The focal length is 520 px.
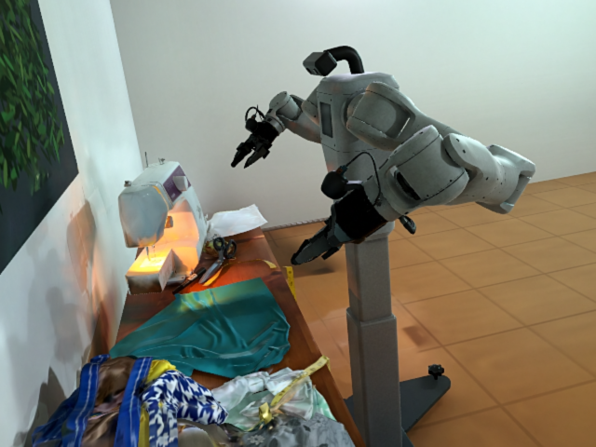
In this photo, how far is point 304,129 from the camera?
1.712 meters

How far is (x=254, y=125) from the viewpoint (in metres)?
1.678

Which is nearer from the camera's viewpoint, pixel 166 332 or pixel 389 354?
pixel 166 332

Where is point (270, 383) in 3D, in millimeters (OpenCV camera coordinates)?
(-48, 280, 905)

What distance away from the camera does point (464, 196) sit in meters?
0.804

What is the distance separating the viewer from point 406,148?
71.8cm

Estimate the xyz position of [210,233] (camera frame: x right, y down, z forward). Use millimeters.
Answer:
(-286, 32, 1698)

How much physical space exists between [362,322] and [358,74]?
0.671 meters

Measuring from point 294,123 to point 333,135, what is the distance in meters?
0.466

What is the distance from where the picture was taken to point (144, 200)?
1.258 meters

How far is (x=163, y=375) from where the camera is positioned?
79.0cm

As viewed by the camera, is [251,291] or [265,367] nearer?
[265,367]

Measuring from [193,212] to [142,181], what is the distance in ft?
0.683

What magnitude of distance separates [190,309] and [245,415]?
0.473m

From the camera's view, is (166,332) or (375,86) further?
(166,332)

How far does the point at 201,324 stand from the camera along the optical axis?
1.202 m

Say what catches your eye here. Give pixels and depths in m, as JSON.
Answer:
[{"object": "yellow tape measure", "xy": [318, 364], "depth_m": 1.000}, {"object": "black handled scissors", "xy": [209, 273], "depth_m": 1.473}, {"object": "yellow cloth", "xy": [163, 367], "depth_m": 0.819}]

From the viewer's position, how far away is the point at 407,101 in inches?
42.16
